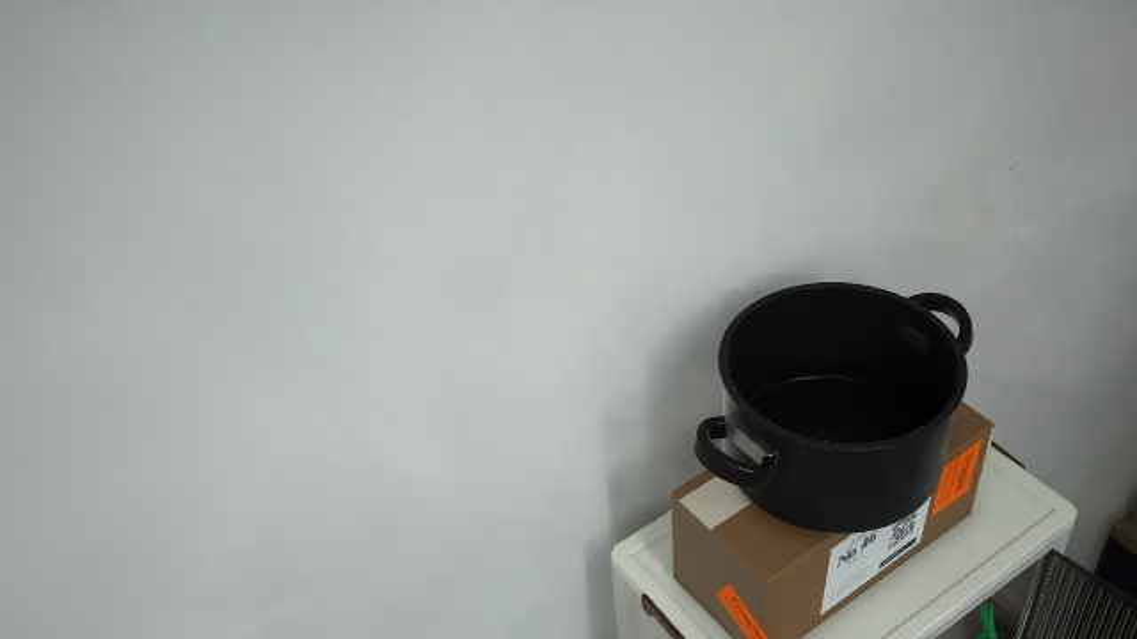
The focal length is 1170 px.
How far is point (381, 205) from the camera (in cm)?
100.3
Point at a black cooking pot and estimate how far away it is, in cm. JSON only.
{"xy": [821, 402], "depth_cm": 131.1}
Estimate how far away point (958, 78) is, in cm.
132.4
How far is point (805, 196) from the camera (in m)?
1.295
